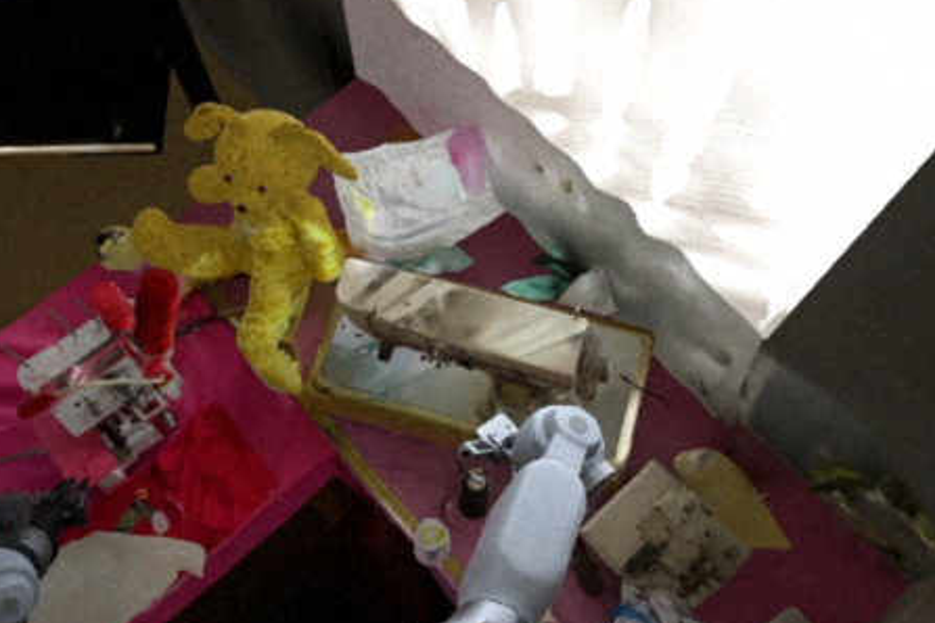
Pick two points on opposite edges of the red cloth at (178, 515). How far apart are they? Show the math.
Actual size ≈ 17.1 cm
Endpoints: (140, 473), (211, 551)
Apparent size = √((211 - 140)² + (551 - 473)²) = 105 px
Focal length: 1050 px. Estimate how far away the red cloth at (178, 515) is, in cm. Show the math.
Depth = focal length × actual size / apparent size = 1050 × 17.1 / 105 = 171.0 cm
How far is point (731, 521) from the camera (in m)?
1.442
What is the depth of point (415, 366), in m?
1.609
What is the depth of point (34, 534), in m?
1.331
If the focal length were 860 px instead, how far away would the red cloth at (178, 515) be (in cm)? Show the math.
Depth = focal length × actual size / apparent size = 860 × 17.1 / 105 = 140.1 cm
